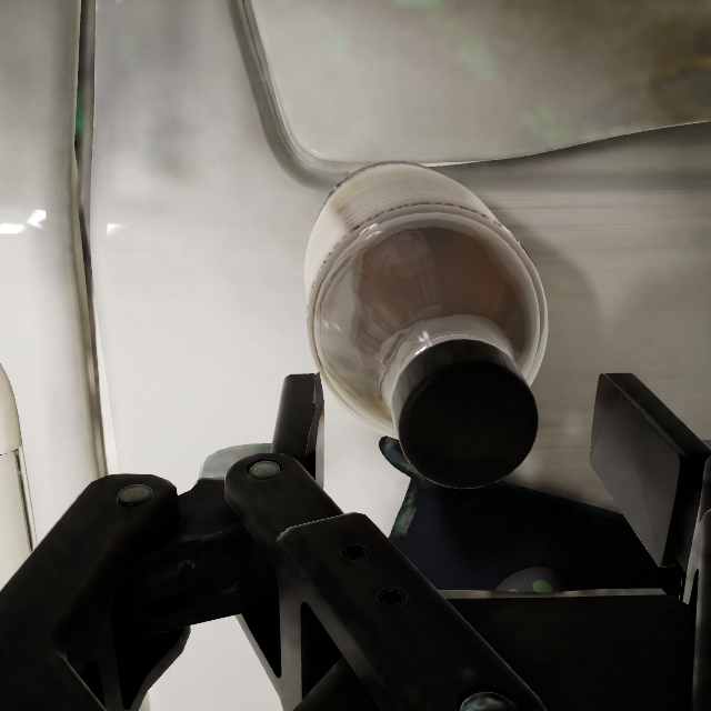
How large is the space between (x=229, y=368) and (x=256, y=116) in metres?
0.108

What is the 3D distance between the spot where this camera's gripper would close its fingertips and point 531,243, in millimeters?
185

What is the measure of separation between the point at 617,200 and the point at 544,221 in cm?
3.2

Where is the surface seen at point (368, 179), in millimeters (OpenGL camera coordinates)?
(4, 60, -274)

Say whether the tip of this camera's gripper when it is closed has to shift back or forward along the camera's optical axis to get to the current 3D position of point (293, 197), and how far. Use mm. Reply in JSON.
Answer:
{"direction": "forward", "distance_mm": 163}

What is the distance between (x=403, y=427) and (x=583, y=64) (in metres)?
0.248

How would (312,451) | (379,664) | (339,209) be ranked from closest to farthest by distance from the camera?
(379,664)
(312,451)
(339,209)

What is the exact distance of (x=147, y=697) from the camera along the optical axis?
43.6cm

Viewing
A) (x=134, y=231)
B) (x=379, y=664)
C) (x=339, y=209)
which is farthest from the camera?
(x=134, y=231)

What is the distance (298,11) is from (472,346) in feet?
0.779

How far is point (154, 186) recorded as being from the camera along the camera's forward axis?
0.332m

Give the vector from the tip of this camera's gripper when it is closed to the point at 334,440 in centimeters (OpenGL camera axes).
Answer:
(-3.1, -2.9, -20.4)

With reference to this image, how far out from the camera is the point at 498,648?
3.54 inches

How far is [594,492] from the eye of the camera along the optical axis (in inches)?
15.46

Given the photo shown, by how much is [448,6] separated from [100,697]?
1.069 ft

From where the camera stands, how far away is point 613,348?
362 millimetres

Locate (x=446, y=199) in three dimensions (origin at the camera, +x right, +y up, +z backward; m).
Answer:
(0.025, 0.044, -0.227)

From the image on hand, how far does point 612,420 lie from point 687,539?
31 millimetres

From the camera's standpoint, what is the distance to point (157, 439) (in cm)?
36.3

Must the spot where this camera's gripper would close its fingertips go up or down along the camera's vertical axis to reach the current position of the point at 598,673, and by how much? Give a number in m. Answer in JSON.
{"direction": "down", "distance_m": 0.024}

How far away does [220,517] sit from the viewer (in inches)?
4.67

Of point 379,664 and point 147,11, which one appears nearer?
point 379,664

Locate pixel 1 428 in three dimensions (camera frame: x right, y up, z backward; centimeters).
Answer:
(-15.3, -3.1, -34.9)

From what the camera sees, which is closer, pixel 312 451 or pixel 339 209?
pixel 312 451

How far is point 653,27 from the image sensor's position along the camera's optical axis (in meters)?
0.352

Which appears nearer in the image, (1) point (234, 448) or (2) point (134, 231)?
(1) point (234, 448)

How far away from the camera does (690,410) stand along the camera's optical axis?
378 mm
